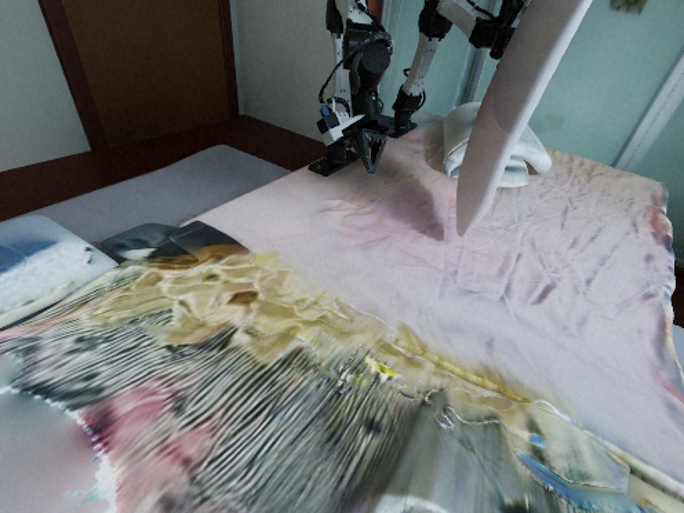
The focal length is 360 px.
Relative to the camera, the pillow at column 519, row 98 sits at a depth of 63.2cm.
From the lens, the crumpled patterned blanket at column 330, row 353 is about 58.0cm away.
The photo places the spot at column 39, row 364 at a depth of 52.6cm.
